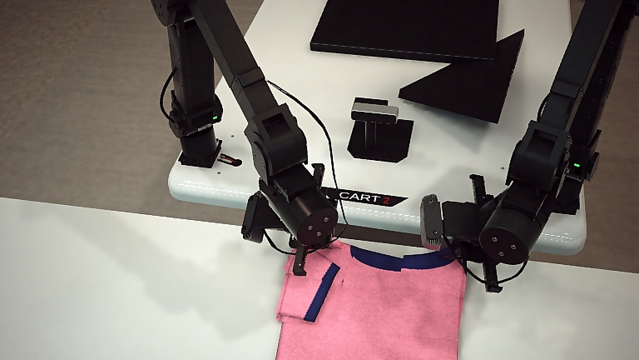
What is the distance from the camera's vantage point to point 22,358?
0.98 meters

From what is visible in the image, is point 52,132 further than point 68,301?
Yes

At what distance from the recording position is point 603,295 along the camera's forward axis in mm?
1025

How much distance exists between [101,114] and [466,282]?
6.291ft

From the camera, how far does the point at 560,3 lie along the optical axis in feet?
5.30

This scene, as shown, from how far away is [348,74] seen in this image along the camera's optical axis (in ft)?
4.73

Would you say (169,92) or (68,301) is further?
(169,92)

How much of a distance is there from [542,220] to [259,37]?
34.56 inches

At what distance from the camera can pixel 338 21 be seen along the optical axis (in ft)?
5.08

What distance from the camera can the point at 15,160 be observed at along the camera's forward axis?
2457mm

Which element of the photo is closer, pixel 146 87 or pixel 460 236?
pixel 460 236

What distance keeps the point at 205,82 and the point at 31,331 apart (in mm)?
439

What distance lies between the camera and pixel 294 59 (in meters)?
1.49

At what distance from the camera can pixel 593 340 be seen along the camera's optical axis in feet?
3.18

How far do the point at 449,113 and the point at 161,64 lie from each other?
178.3 cm

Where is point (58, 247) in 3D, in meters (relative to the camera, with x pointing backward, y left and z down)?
(-1.129, 0.411, 0.107)

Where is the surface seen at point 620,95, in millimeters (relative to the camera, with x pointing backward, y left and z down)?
(-2604, -1094, -307)

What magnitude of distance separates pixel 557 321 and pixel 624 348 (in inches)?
3.55

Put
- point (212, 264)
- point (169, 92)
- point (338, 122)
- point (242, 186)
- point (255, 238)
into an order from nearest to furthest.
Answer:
1. point (255, 238)
2. point (212, 264)
3. point (242, 186)
4. point (338, 122)
5. point (169, 92)

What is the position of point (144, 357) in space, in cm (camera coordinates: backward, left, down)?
(-97.6, 23.9, 24.1)

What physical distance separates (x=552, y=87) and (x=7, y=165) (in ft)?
6.85

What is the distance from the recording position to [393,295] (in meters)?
1.02

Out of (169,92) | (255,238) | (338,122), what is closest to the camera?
(255,238)
